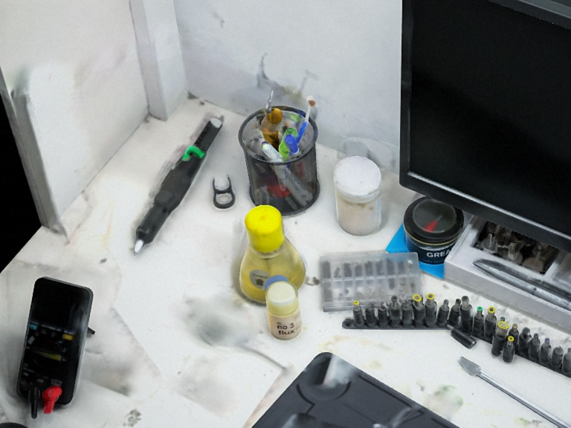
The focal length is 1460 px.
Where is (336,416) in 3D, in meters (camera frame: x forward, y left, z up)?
(1.537, -0.054, -0.214)

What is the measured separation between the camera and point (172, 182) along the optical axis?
172.7 cm

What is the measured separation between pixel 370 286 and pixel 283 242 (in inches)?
4.36

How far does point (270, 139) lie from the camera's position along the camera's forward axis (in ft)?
5.54

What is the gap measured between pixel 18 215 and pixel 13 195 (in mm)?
39

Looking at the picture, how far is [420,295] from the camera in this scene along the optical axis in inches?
63.62

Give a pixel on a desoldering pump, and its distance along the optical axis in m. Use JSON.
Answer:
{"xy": [171, 187], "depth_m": 1.723}

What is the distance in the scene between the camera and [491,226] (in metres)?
1.66

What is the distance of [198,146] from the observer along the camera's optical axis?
1.77 m

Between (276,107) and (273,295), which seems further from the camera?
(276,107)

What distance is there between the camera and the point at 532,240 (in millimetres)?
1647

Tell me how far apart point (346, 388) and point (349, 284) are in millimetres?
131

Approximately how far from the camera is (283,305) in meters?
1.57

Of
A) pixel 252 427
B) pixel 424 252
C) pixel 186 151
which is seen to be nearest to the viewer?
pixel 252 427

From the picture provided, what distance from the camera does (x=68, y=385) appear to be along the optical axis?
155.6 cm

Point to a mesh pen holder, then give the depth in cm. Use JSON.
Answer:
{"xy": [271, 169], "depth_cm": 165.8}

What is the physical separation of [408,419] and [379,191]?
0.27m

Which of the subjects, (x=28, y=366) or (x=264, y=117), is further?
(x=264, y=117)

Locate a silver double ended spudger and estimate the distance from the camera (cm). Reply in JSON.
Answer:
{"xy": [487, 377], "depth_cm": 155.5}

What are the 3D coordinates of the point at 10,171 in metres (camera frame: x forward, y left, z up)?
(1.836, 0.346, 0.054)

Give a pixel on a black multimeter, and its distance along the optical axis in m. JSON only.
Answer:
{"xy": [61, 342], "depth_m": 1.551}
